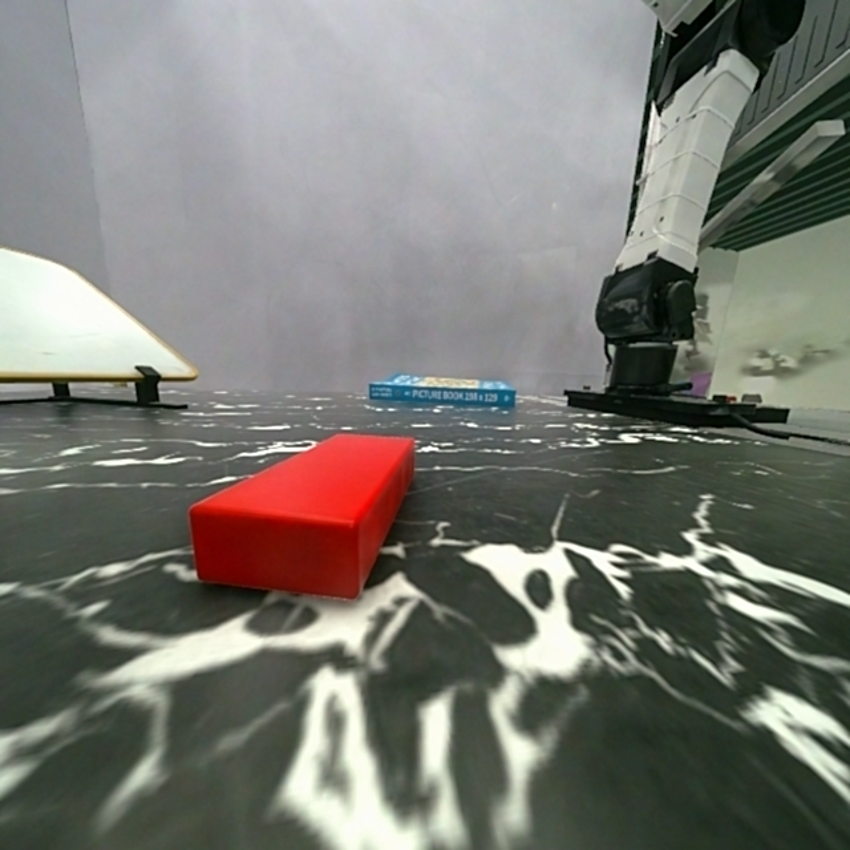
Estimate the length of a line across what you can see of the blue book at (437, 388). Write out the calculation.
Actual span ≈ 19.6 cm
Endpoints: (369, 385), (516, 393)
Span in pixels = √((516 − 369)² + (393 − 385)²) = 147 px
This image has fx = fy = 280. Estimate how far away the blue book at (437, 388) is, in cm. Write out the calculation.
Depth = focal length × actual span / span in pixels = 280 × 19.6 / 147 = 37.3 cm
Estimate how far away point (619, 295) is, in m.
0.32
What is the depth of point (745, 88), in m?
0.28
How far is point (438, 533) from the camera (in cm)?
6.6
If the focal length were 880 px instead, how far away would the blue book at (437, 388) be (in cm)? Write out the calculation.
Depth = focal length × actual span / span in pixels = 880 × 19.6 / 147 = 117.3 cm
